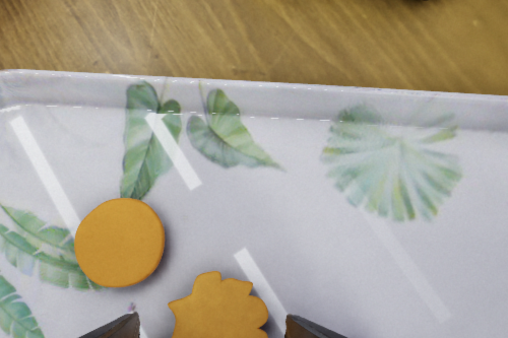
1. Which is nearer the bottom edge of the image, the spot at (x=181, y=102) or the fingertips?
The fingertips
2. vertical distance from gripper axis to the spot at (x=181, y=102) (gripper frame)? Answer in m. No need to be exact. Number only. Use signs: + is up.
0.06
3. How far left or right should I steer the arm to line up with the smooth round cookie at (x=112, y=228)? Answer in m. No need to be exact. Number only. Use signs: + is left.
0.05
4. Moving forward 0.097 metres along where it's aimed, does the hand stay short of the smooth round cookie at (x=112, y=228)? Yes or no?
No
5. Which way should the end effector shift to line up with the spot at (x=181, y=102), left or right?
left
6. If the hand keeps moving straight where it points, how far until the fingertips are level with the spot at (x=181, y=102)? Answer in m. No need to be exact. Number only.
0.09
